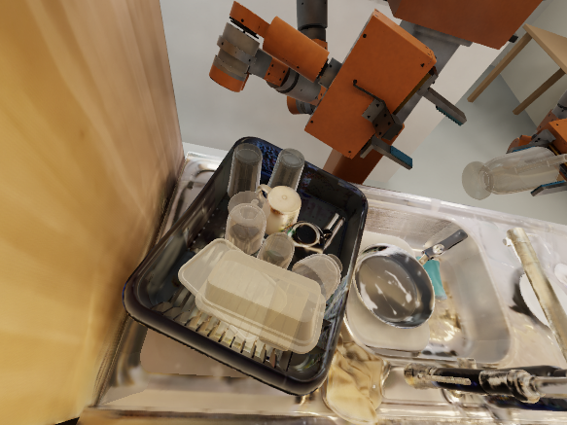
### Now determine: the translucent plastic container at (274, 304) or pixel (182, 260), which is farther from the camera?
[A] pixel (182, 260)
[B] the translucent plastic container at (274, 304)
A

### Is the clear cup at (252, 221) nearer the camera than the frying pan at (380, 270), or is it the reverse?
[A] the frying pan
[B] the clear cup
B

### Need to know the nearer one: pixel (364, 218) or pixel (238, 50).
[A] pixel (364, 218)
[B] pixel (238, 50)
B

### Which sits closer to the camera, pixel (462, 27) or pixel (451, 296), in this frame?
[A] pixel (462, 27)
[B] pixel (451, 296)
A

### Between pixel (234, 82) and pixel (204, 117), what's closest to the camera?
[A] pixel (204, 117)
[B] pixel (234, 82)
B

